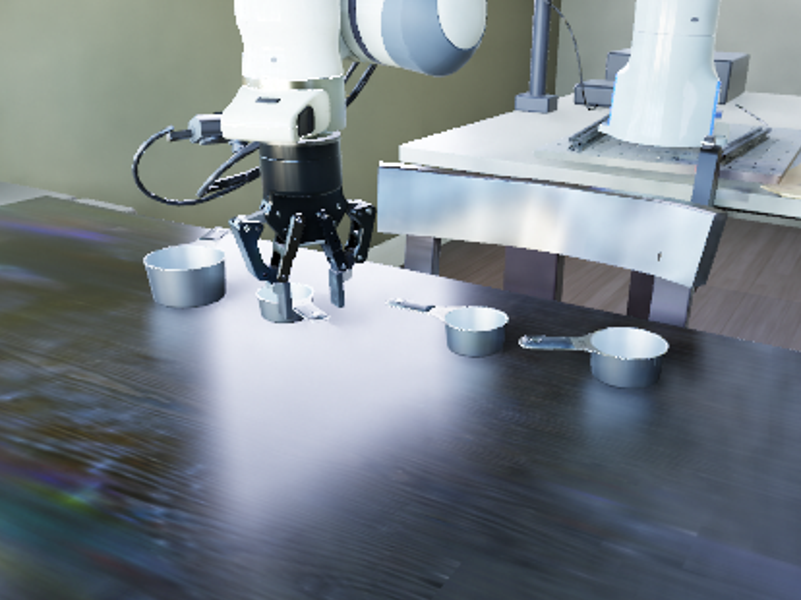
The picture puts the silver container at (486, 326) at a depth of 0.85 m.
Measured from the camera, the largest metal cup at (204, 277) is 0.89 m away.
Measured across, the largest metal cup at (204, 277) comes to 0.08 m.
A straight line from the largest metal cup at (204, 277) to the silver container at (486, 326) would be 0.31 m long.
